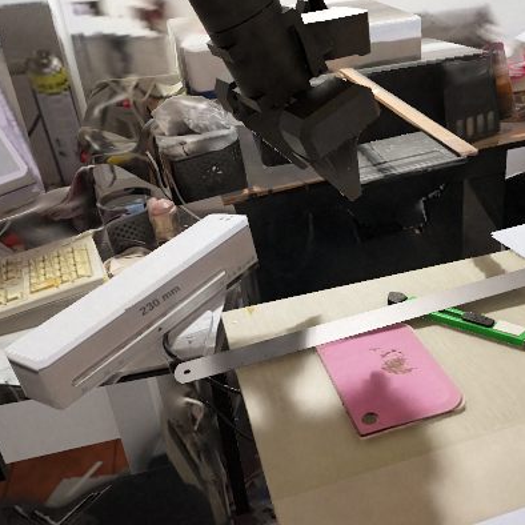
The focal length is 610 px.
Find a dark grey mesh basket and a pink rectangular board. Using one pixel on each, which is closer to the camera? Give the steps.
Dark grey mesh basket: at (200, 167), depth: about 93.0 cm
Pink rectangular board: at (369, 368), depth: about 46.9 cm
Compare the depths: 46.9 < 93.0
Closer to the camera: pink rectangular board
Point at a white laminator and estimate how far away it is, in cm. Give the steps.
Pixel: (201, 272)
Edge pixels: (22, 387), (251, 237)
Apparent size = sqrt((251 - 22)^2 + (387 - 237)^2) = 274 px
Actual size: about 33.1 cm
Distance = focal length * actual size / apparent size = 610 * 33.1 / 274 = 73.7 cm
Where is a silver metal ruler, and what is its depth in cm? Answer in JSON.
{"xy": [247, 353], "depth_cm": 49.7}
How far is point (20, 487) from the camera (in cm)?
146.2
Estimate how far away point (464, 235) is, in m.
1.276
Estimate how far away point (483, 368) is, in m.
0.465
